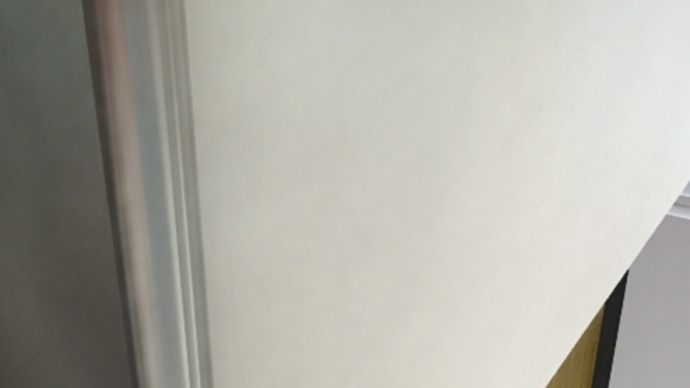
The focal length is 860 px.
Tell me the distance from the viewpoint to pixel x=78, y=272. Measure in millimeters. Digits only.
238

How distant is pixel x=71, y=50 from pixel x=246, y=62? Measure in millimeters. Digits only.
58

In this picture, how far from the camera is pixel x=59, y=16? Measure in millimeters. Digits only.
206

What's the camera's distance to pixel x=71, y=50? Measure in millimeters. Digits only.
209

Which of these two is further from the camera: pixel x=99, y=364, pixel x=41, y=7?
pixel x=99, y=364

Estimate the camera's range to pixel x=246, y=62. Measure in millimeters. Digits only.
253

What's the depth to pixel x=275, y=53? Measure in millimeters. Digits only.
265

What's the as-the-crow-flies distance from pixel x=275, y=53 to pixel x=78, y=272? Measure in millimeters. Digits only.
88

